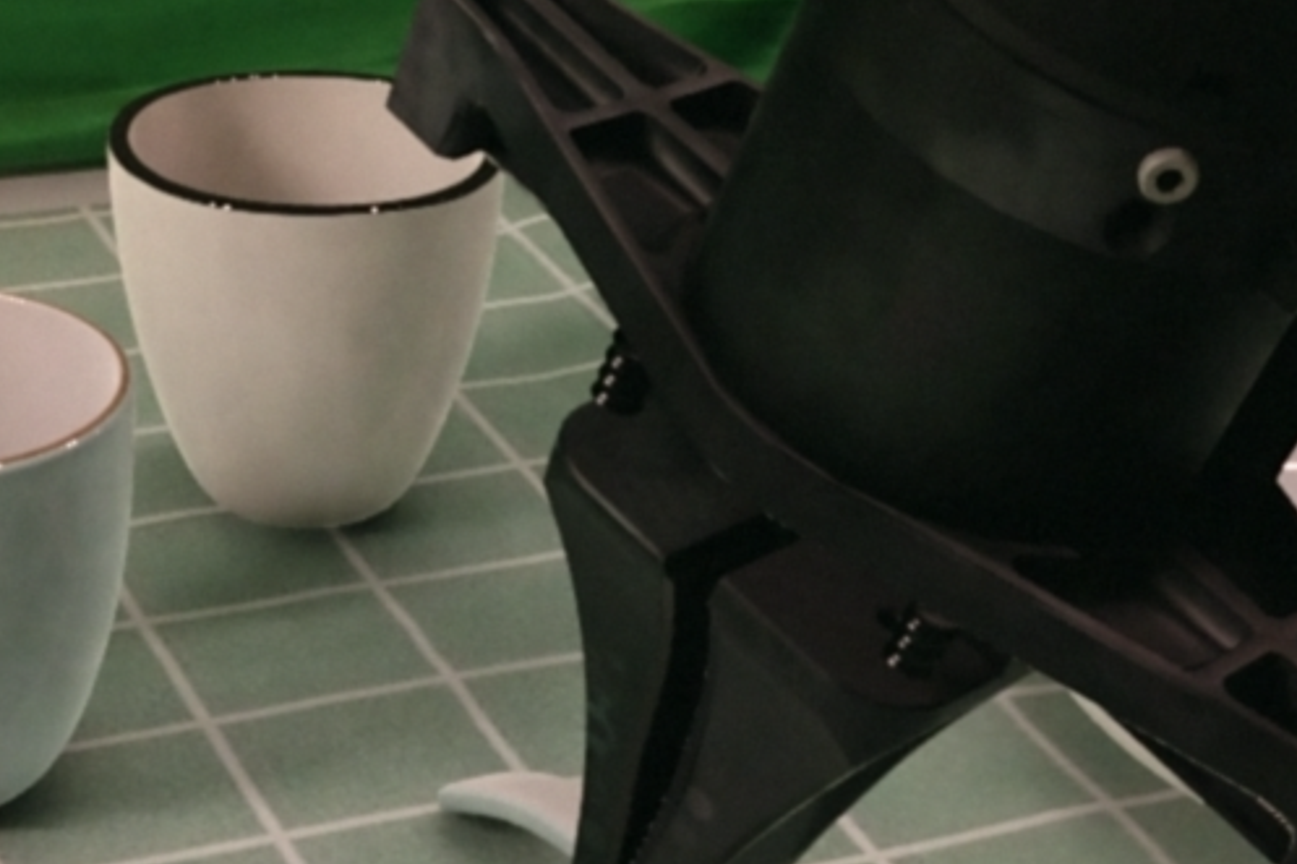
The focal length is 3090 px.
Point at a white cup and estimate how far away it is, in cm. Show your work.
Pixel: (343, 379)
Edges: (305, 71), (305, 526)
Size in pixels = 526 − 71 = 455 px
Physical size ≈ 9.3 cm
Distance = focal length × physical size / size in pixels = 3090 × 9.3 / 455 = 63.2 cm
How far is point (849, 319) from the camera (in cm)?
29.0
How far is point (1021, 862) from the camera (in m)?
0.531
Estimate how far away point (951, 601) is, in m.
0.300
